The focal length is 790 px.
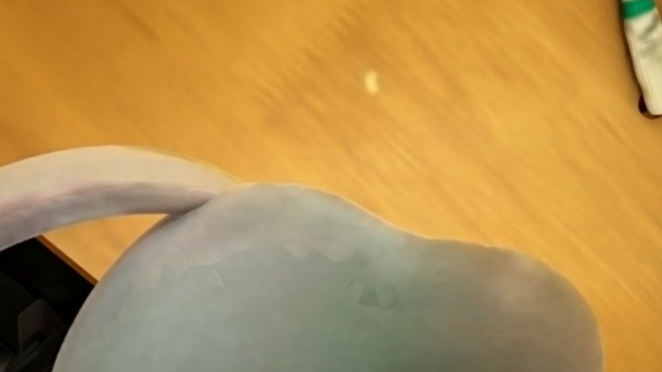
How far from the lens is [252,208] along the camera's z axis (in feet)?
0.28

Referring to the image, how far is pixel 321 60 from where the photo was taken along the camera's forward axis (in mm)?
225

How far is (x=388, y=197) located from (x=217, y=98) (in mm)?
58

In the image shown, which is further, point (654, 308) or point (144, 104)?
point (654, 308)

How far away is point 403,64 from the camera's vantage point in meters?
0.23

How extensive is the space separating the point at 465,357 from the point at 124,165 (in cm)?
4.4

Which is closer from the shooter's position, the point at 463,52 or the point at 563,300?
the point at 563,300

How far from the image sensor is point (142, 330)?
8.2cm

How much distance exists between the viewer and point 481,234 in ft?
0.80

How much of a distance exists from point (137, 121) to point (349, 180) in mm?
64

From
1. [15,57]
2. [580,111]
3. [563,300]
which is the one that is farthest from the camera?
[580,111]

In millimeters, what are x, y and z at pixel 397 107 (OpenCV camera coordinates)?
(19, -23, 231)

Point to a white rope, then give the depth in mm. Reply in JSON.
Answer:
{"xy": [658, 62], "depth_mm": 232}

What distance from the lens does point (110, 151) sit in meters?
0.10

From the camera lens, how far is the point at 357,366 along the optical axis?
0.08 m

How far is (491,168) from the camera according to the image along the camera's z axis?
23.9 cm

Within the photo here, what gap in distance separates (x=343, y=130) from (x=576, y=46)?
2.80 inches

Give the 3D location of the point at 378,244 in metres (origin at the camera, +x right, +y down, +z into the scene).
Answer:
(0.005, 0.006, 0.085)
